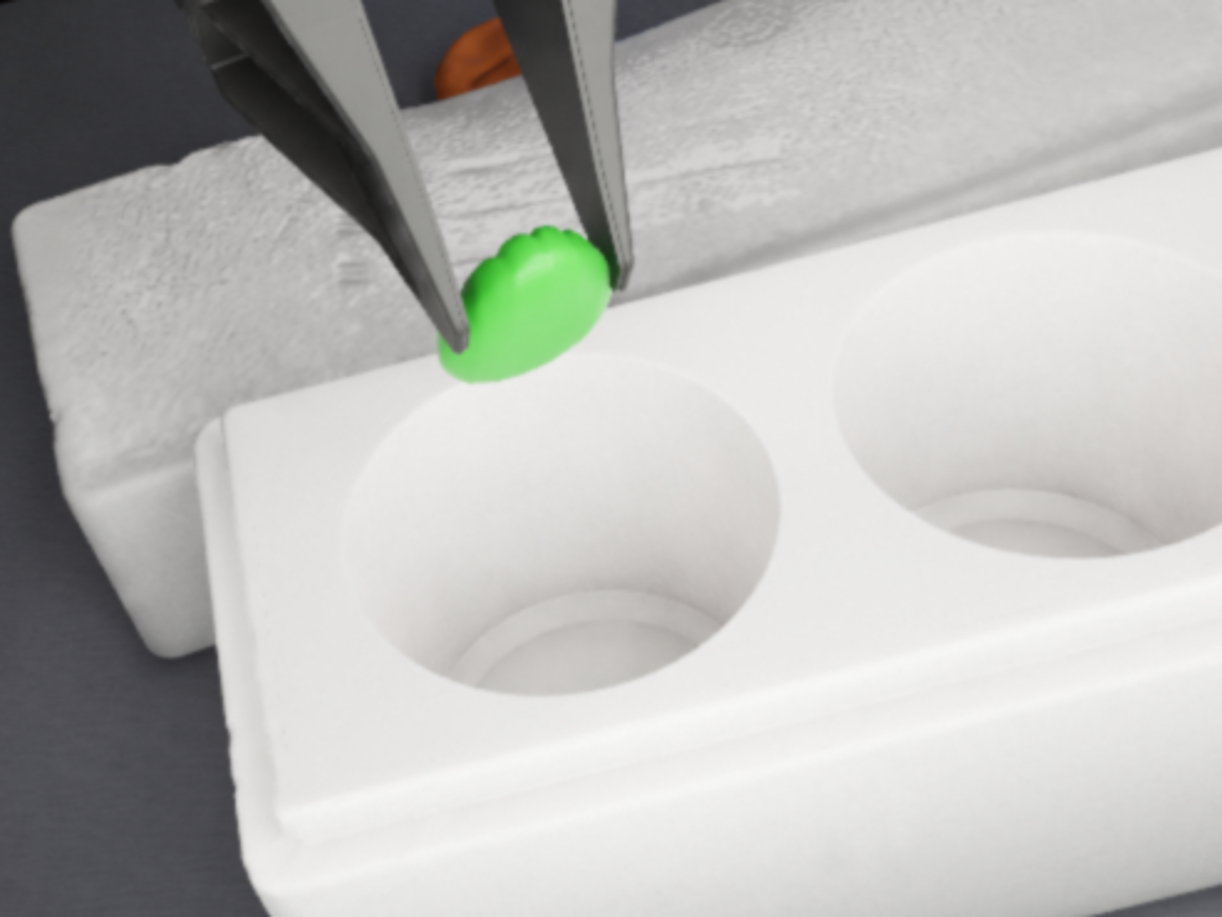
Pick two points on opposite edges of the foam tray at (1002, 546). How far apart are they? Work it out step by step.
Actual size ≈ 17.7 cm
Edge pixels: (912, 228), (1084, 916)
Size in the image = √((1084 − 912)² + (916 − 228)²) = 709 px
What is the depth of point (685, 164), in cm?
51.7
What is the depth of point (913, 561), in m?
0.354
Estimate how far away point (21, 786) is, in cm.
52.0
